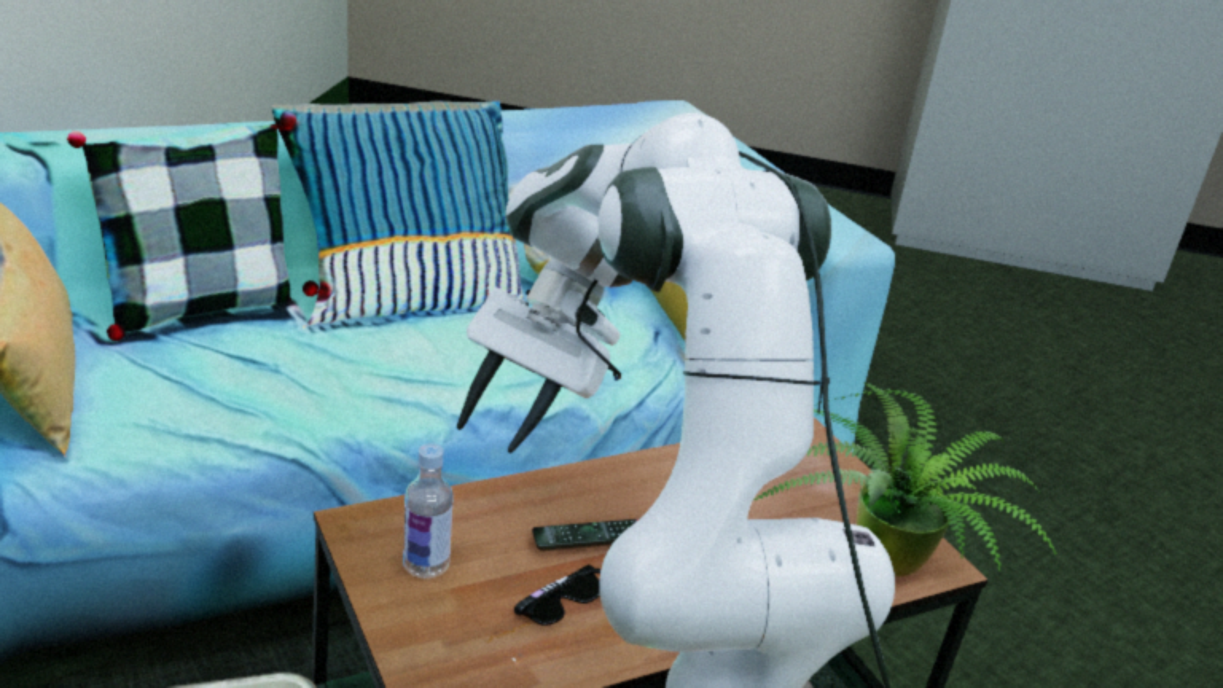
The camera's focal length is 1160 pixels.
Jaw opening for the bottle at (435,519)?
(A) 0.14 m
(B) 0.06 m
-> (B) 0.06 m
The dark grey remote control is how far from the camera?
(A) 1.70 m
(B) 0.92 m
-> (A) 1.70 m
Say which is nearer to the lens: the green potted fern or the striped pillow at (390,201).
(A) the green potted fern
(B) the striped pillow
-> (A) the green potted fern
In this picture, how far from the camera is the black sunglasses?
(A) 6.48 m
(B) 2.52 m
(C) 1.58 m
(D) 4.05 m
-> (C) 1.58 m
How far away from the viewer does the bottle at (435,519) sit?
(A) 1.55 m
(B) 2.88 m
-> (A) 1.55 m
